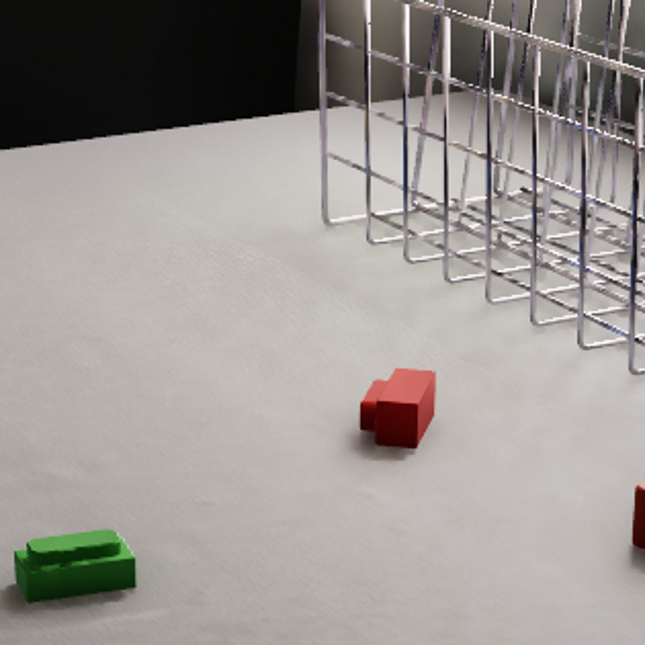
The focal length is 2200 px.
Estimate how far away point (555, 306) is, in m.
0.801
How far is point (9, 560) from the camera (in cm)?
60.4
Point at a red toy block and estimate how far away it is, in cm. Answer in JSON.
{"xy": [404, 422], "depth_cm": 67.2}
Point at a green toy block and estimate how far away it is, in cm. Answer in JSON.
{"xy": [115, 564], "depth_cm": 58.2}
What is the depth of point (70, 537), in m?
0.586
